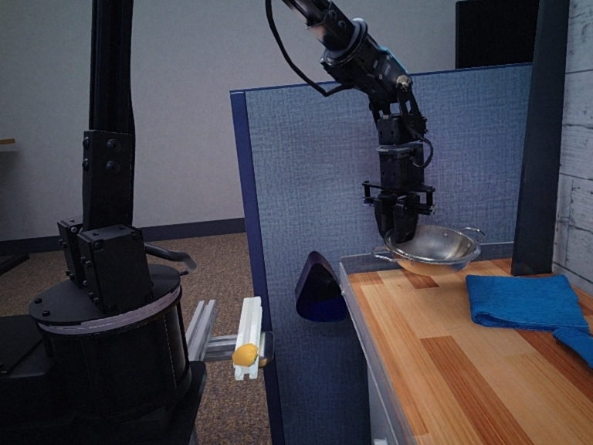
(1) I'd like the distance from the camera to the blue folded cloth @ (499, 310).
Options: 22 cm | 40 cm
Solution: 40 cm
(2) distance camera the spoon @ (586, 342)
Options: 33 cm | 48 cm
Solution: 33 cm
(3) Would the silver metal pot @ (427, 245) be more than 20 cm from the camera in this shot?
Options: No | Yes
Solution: Yes
